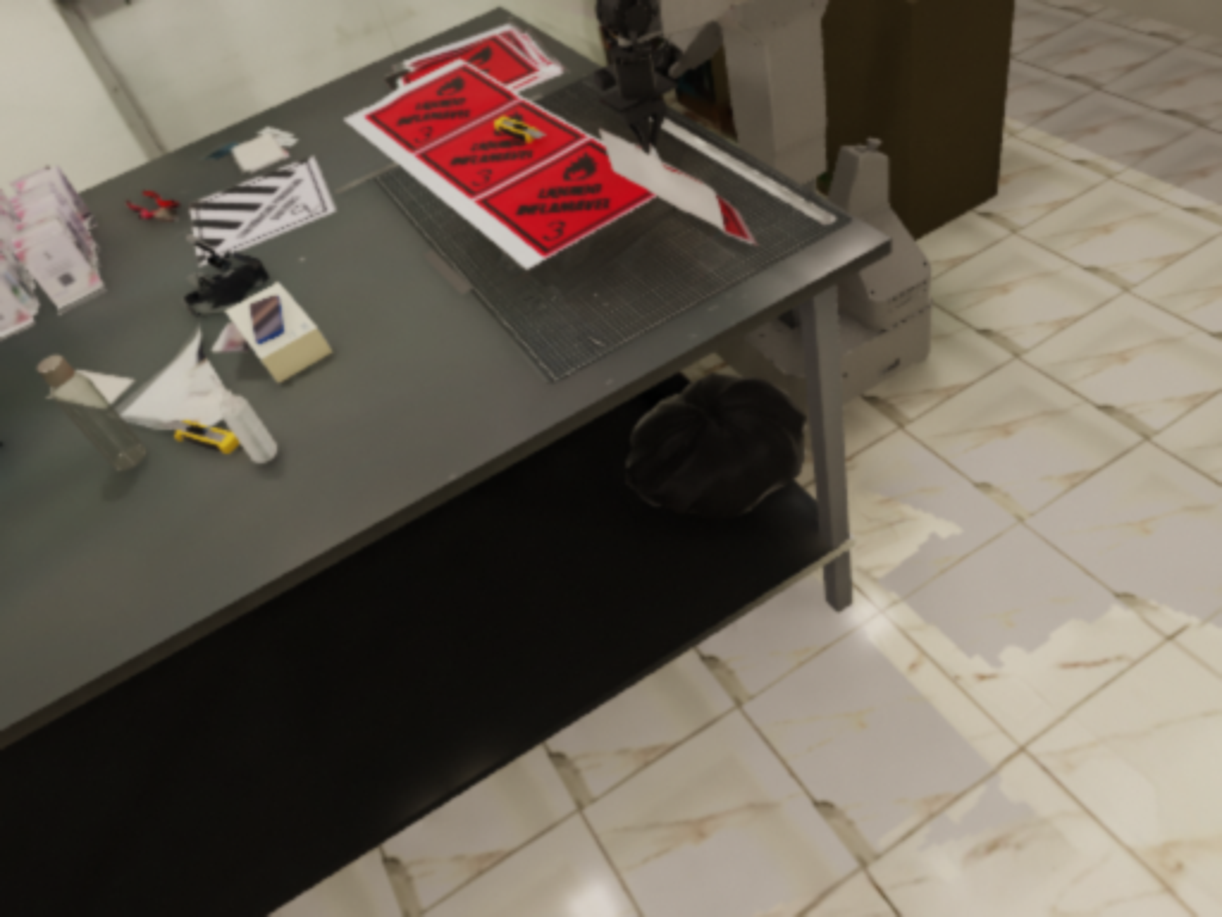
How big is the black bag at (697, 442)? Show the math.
True size ≈ 41.0 cm
Opposite edges: (632, 433), (803, 458)
Size in pixels = √((803 - 632)² + (458 - 433)²) = 173 px
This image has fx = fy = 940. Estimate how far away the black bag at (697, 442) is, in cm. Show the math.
Distance = focal length × true size / size in pixels = 940 × 41.0 / 173 = 222.8 cm
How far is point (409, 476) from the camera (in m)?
1.405
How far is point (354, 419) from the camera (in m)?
1.526
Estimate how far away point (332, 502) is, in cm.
140.2
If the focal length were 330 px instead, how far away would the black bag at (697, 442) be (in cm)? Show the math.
Distance = focal length × true size / size in pixels = 330 × 41.0 / 173 = 78.2 cm
